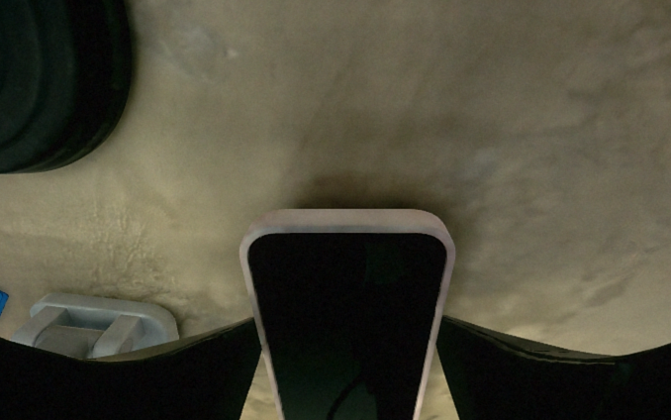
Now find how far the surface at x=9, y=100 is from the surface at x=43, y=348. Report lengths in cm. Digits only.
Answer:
10.2
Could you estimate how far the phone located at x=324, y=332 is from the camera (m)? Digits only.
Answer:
0.120
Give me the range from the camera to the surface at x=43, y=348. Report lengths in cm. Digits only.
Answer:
12.9
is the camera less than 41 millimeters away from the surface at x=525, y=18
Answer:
no
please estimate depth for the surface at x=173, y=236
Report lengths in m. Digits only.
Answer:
0.131
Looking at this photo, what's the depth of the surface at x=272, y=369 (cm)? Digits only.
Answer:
13.5
